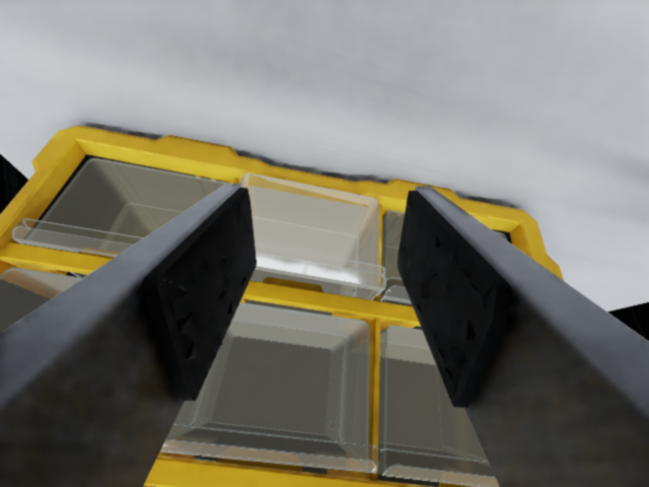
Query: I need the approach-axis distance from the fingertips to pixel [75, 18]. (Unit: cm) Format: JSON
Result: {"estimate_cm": 12.5}
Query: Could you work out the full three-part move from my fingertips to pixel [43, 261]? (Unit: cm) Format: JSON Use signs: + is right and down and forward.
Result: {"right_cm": -17.4, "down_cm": 5.5, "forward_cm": 7.2}
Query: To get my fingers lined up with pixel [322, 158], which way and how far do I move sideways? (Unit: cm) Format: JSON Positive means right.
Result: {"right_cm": -0.5}
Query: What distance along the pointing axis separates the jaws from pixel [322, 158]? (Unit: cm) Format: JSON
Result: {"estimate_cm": 16.4}
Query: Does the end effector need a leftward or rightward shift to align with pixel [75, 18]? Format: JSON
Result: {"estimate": "left"}
